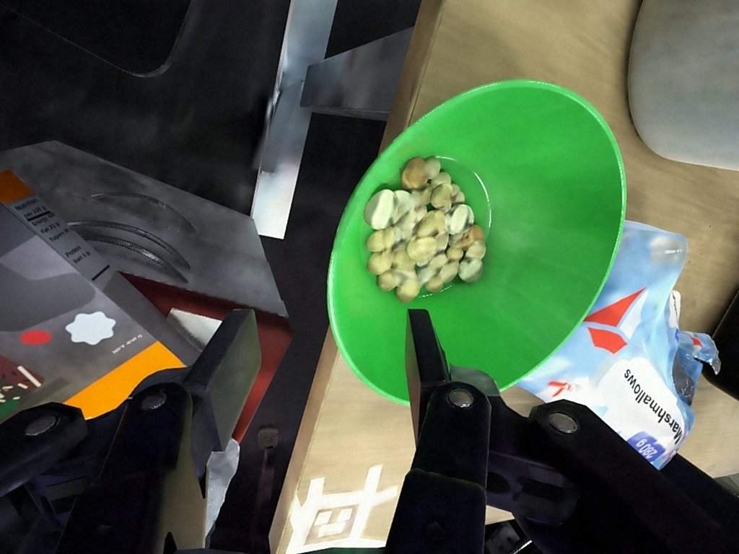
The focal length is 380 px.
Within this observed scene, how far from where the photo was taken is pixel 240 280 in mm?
519

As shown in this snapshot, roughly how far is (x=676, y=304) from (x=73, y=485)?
1.201ft

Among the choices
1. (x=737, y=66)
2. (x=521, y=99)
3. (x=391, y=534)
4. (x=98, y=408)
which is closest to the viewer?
(x=391, y=534)

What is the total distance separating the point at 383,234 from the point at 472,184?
64mm

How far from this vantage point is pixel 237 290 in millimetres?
480

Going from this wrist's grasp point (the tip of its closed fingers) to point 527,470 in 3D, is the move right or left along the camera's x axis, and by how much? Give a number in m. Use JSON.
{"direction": "right", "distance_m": 0.042}

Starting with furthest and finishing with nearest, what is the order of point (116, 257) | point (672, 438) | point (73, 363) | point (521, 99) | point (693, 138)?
point (116, 257) > point (73, 363) > point (672, 438) > point (693, 138) > point (521, 99)

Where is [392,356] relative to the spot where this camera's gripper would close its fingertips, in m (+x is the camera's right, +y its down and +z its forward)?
(0.026, 0.026, 0.081)

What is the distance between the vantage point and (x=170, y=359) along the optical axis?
356 mm

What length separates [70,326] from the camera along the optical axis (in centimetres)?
31.4

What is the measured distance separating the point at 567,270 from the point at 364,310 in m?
0.120

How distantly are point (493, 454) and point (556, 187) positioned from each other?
0.176 meters

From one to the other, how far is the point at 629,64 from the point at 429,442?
274 millimetres

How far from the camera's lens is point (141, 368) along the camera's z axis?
34.9cm

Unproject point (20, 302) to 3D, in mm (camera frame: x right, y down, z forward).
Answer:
(-274, 20, 295)

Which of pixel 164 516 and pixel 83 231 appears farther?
pixel 83 231

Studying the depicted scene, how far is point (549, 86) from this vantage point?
0.471 feet

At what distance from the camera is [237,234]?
71.5cm

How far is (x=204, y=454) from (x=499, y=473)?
64 mm

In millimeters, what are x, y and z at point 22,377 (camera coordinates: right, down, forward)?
(-294, 85, 317)

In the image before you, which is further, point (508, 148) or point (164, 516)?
point (508, 148)

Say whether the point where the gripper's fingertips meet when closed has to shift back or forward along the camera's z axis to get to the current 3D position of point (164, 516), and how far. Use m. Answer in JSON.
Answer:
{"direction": "back", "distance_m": 0.071}

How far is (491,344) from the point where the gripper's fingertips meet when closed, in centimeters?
13.7

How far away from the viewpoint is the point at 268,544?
3.938 ft

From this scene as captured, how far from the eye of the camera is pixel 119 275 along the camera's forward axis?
351 mm

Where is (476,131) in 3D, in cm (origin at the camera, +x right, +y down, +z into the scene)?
(5.4, -7.3, 18.9)

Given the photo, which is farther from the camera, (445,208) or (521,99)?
(445,208)
